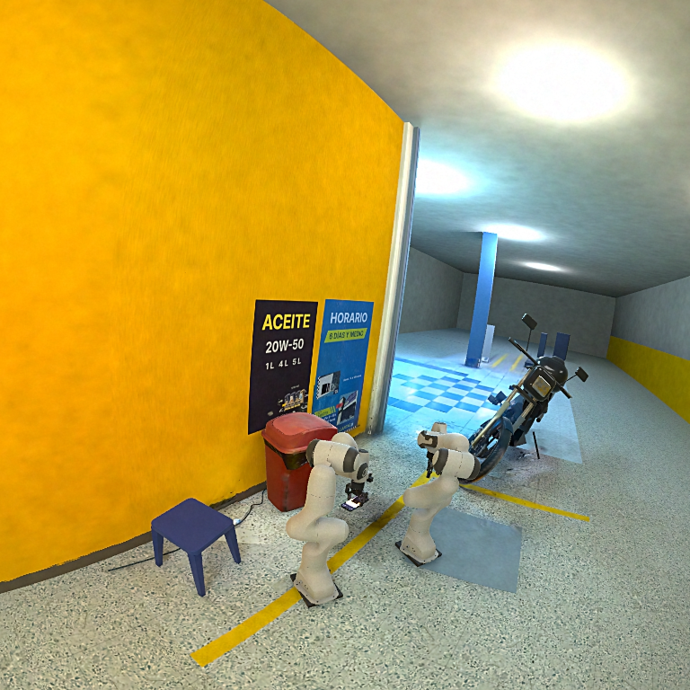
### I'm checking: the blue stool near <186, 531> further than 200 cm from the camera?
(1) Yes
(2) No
(2)

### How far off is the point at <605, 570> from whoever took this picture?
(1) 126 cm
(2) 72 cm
(1)

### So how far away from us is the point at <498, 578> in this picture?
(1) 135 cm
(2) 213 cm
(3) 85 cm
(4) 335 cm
(1)

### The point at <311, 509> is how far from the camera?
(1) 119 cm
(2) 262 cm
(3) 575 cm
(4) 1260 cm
(1)

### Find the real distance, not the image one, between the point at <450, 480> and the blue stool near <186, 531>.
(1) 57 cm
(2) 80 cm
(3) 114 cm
(3)

